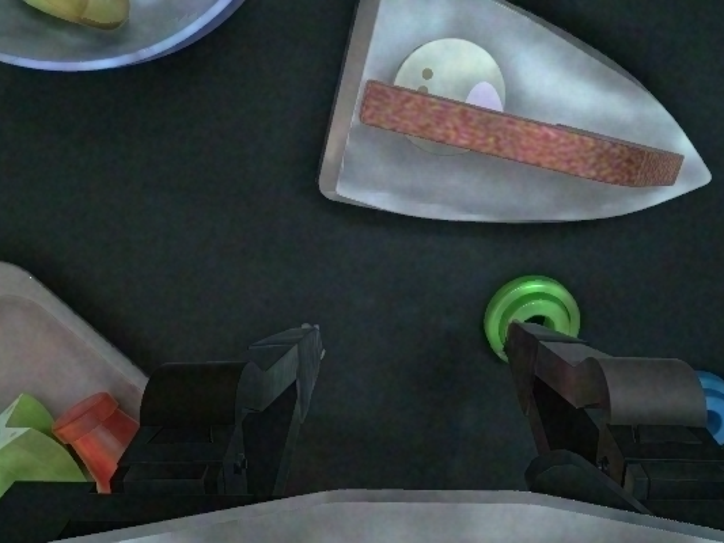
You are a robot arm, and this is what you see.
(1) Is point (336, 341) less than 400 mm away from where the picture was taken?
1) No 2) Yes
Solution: 2
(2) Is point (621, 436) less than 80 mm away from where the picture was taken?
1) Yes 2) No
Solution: 2
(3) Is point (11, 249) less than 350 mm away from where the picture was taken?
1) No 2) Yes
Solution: 2
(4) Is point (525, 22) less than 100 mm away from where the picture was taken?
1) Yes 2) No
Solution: 2
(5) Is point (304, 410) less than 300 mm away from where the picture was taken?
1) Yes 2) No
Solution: 1
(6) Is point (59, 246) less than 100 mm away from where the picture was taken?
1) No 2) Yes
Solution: 1
